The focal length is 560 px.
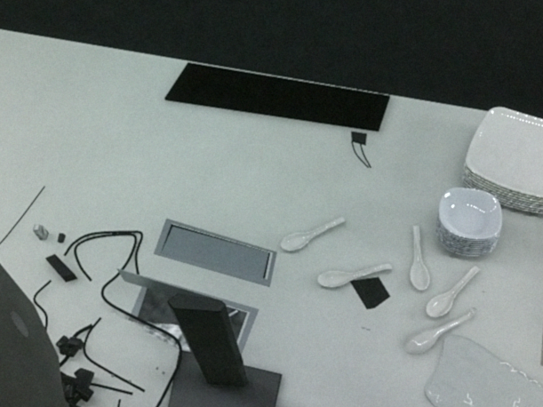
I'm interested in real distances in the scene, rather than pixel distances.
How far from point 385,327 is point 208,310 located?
473mm

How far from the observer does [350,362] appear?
1122 millimetres

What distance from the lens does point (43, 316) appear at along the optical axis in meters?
1.231

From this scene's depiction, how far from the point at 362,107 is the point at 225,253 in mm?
569

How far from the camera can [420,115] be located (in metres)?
1.520

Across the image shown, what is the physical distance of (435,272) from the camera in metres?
1.230

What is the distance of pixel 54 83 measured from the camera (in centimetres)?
172.5

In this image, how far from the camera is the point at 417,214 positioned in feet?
4.349

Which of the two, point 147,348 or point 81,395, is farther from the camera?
point 147,348

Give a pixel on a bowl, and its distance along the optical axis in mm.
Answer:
(463, 207), 1241 mm

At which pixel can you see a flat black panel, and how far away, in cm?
[250,96], 159.7 cm

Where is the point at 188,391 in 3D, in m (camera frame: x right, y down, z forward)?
(-0.163, 0.370, 1.094)

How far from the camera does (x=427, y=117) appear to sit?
4.961 ft

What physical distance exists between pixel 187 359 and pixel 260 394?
6.55 inches

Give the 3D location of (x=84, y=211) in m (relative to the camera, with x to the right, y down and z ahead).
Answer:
(-0.475, 0.022, 1.405)

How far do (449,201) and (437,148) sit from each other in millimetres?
250

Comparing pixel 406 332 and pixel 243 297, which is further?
pixel 243 297

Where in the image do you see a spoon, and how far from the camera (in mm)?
(417, 277), 1222 mm

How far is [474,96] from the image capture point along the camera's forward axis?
2608 millimetres

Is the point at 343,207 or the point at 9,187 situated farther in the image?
the point at 9,187
